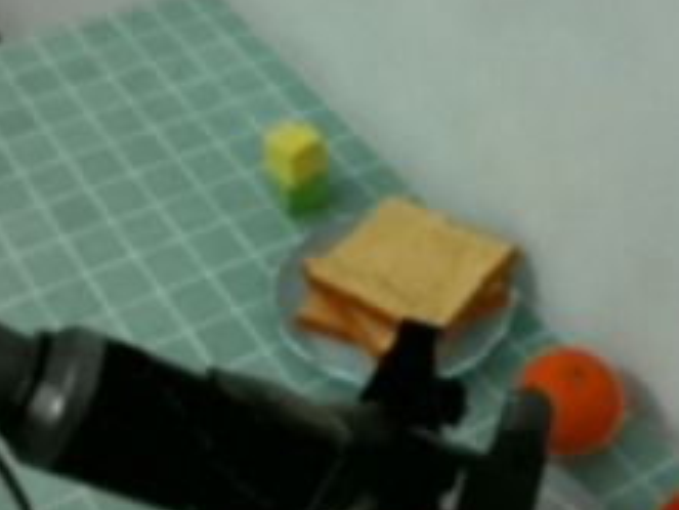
(1) What distance separates the brown bread slice at (397, 262) from the camera (centimeters)? Answer in JSON.
Solution: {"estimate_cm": 87.9}
(2) Tell me: the surface at (99, 360) or the surface at (434, 130), which is nearer the camera? Answer in JSON.
Solution: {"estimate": "surface at (99, 360)"}
(3) I wonder if the surface at (514, 490) is further away from the camera than the surface at (158, 13). Answer in JSON.
Solution: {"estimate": false}
